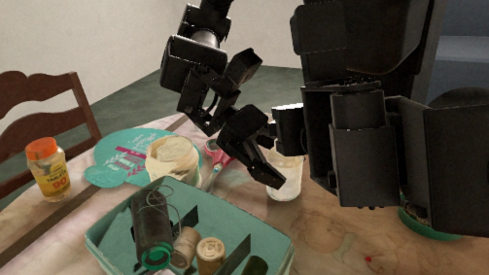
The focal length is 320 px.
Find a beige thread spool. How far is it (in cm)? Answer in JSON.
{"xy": [182, 253], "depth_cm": 39.9}
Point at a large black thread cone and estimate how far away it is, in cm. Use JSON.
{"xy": [154, 250], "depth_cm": 35.8}
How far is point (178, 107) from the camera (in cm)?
57.7
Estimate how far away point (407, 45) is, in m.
0.542
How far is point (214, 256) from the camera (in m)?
0.379
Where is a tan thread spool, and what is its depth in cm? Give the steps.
Position in the image: (216, 256)
Opposite edges: (197, 266), (222, 242)
Size in the image = √((222 - 197)² + (266 - 242)²) = 35 px
True size ≈ 4.1 cm
Depth = focal length · true size / size in the image = 320 · 4.1 / 35 = 37.5 cm
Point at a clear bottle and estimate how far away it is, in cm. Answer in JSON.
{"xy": [56, 186], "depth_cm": 55.0}
